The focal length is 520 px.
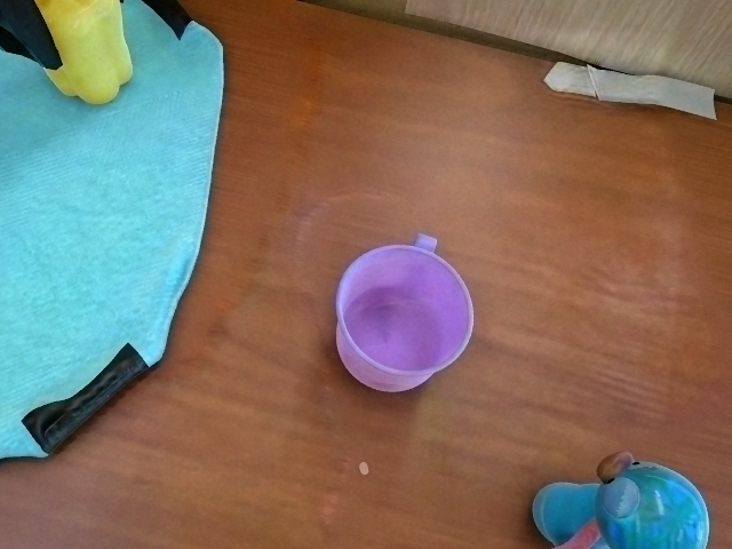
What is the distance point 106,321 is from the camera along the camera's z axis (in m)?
0.225

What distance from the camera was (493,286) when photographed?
0.256 metres

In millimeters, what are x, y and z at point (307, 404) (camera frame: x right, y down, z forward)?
(-25, 56, 222)

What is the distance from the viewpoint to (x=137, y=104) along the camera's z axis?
0.277m

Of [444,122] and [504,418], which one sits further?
[444,122]

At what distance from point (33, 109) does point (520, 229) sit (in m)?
0.262

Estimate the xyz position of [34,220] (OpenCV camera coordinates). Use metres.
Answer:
(-0.156, -0.026, 0.241)

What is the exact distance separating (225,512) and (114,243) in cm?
13.1

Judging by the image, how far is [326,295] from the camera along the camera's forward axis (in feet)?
0.800

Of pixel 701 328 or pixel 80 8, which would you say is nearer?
pixel 80 8

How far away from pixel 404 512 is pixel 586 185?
19.6 centimetres

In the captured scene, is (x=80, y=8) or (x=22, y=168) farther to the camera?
(x=22, y=168)

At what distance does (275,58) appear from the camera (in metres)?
0.303

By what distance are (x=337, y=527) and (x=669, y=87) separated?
0.313m

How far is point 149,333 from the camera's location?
221 mm

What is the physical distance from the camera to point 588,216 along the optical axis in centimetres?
28.0

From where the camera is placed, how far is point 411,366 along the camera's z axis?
0.232m
